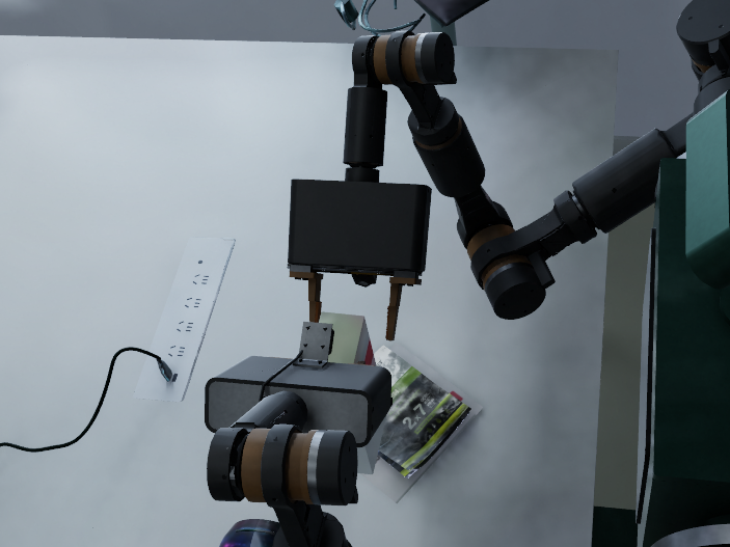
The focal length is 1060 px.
est. distance the black cable @ [167, 375] to the spot at [166, 53] (cm):
69
the spot at [442, 116] z-depth (cm):
115
camera-to-black cable @ [167, 375] distance (cm):
149
